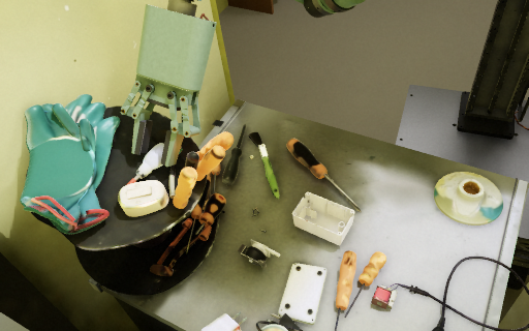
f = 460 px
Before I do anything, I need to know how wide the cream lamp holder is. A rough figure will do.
0.12 meters
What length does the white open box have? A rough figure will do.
0.10 meters
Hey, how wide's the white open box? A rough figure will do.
0.06 meters
